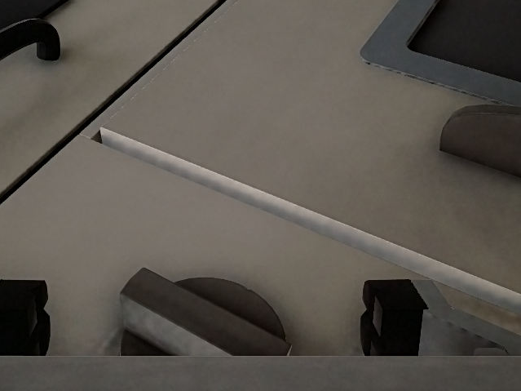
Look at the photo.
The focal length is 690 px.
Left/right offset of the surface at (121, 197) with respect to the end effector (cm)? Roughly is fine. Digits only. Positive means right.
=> -3
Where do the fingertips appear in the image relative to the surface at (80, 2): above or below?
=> below
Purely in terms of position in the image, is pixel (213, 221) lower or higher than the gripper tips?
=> higher
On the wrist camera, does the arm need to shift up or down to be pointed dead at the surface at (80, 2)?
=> up
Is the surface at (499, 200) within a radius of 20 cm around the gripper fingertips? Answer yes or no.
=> yes
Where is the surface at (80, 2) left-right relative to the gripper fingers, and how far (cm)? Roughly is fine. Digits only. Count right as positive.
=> -6
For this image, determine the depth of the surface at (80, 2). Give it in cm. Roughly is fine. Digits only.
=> 30
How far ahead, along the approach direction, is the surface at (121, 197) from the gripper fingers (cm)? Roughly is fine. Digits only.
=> 6
